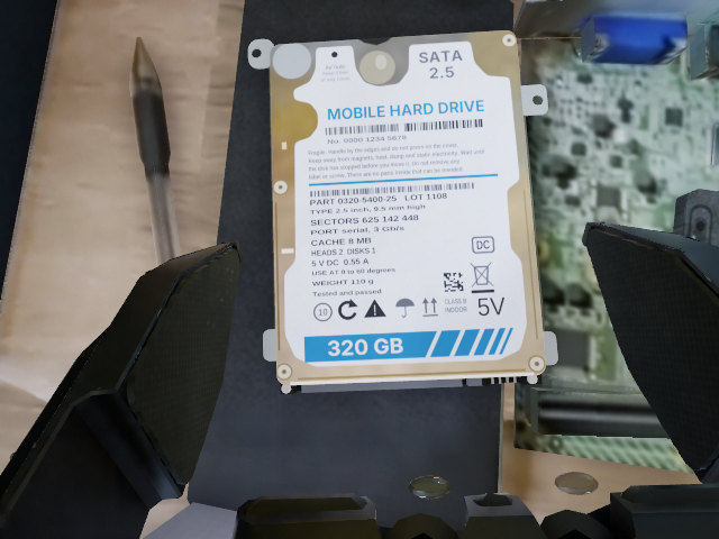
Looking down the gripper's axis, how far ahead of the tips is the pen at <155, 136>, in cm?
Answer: The pen at <155, 136>: 6.4 cm.
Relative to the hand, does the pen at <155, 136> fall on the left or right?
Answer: It's left for the pen at <155, 136>.
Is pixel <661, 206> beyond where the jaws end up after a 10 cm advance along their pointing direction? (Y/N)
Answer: N.
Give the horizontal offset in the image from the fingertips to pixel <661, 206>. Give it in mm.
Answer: It comes to 90 mm right.
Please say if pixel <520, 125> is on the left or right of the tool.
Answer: Going by the photo, right.
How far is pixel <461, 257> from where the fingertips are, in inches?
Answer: 0.8 in from the fingertips.
